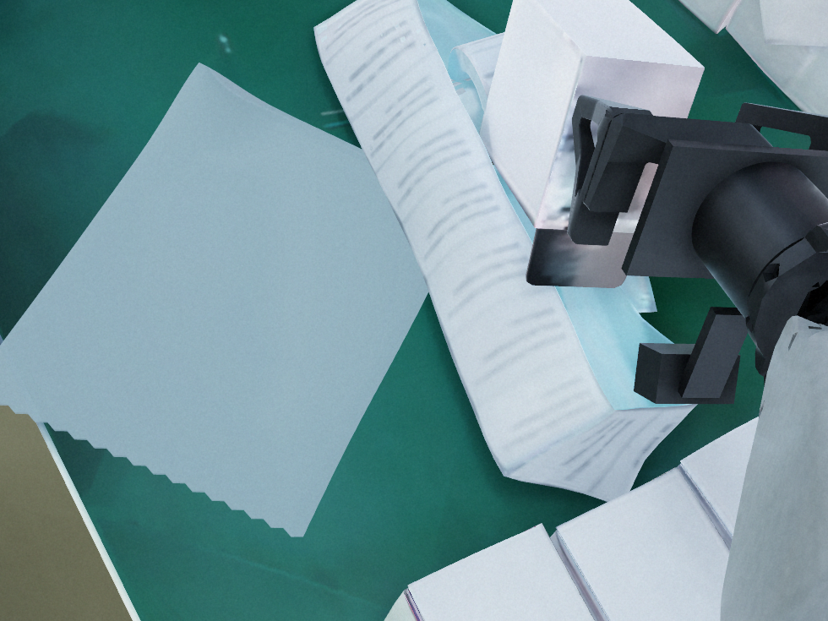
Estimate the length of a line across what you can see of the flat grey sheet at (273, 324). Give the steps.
Actual span ≈ 20.1 cm
Edges: (86, 228), (381, 380)
Span in pixels = √((381 − 86)² + (380 − 228)²) = 332 px
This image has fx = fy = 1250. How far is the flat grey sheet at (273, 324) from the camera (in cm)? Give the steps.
Depth = focal length × actual span ÷ span in pixels = 1250 × 20.1 ÷ 332 = 75.7 cm
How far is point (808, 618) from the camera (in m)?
0.295
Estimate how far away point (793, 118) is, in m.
0.595
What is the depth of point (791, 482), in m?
0.347
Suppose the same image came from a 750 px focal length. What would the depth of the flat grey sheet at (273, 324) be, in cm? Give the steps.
Depth = focal length × actual span ÷ span in pixels = 750 × 20.1 ÷ 332 = 45.4 cm
